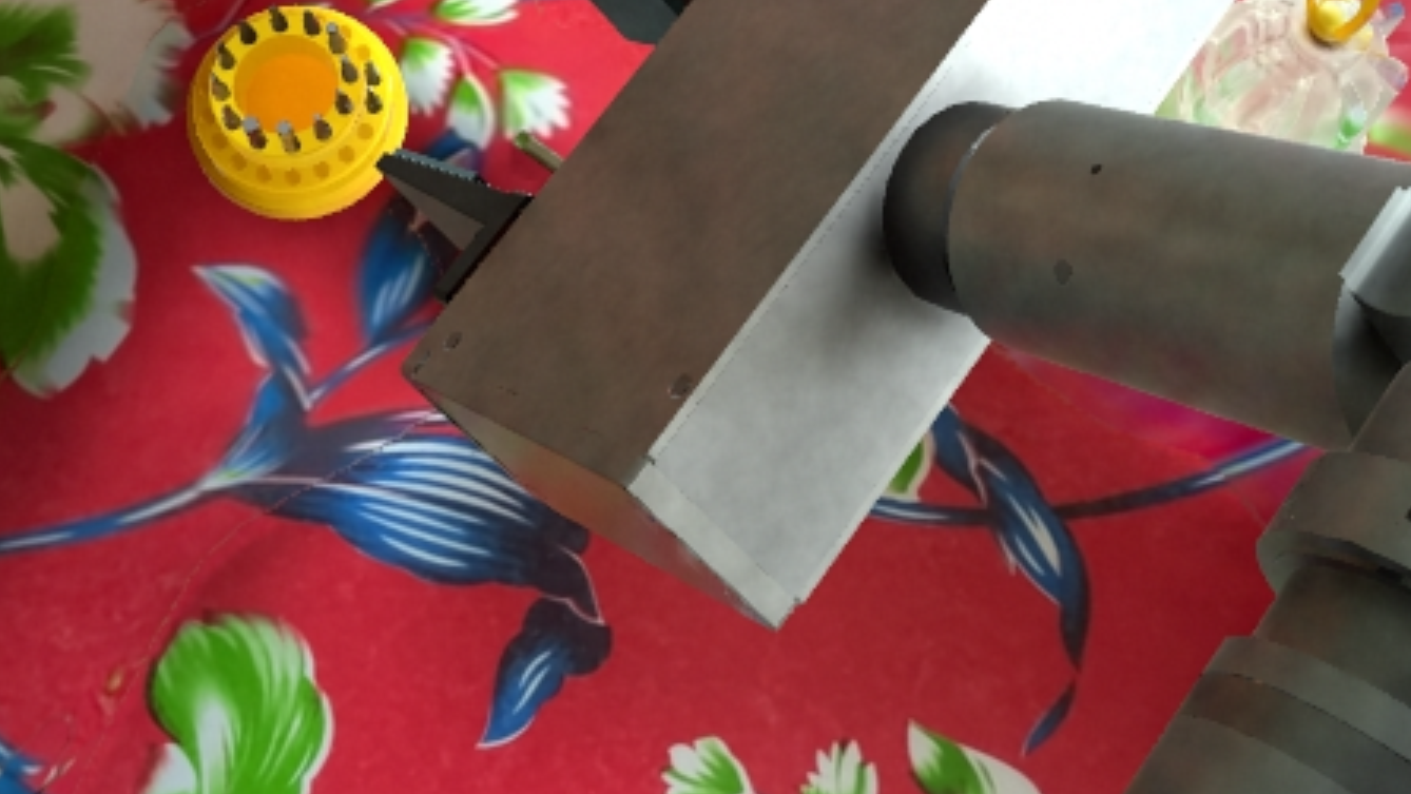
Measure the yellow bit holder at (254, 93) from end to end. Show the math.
Real size ≈ 5.5 cm
Edge pixels: (186, 112), (407, 112)
Size in pixels = 407 − 186 = 221 px
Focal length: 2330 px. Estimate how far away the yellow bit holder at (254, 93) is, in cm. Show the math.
Distance = focal length × real size ÷ size in pixels = 2330 × 5.5 ÷ 221 = 58.0 cm
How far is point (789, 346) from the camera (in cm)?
38.4
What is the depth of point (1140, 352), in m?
0.339
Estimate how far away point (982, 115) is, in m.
0.387
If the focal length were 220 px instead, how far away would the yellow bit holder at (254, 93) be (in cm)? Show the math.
Distance = focal length × real size ÷ size in pixels = 220 × 5.5 ÷ 221 = 5.5 cm
